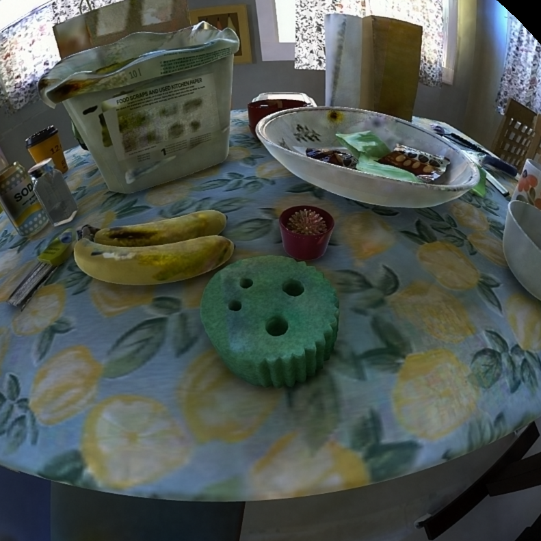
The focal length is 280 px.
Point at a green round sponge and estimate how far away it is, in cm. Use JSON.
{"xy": [262, 338], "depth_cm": 17.0}
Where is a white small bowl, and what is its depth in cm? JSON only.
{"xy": [526, 225], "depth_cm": 21.2}
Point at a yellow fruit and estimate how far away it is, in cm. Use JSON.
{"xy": [168, 245], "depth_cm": 24.6}
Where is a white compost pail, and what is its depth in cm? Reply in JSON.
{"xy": [161, 126], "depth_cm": 32.1}
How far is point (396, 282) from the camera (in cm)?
22.9
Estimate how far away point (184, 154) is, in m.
0.37
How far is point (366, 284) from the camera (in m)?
0.23
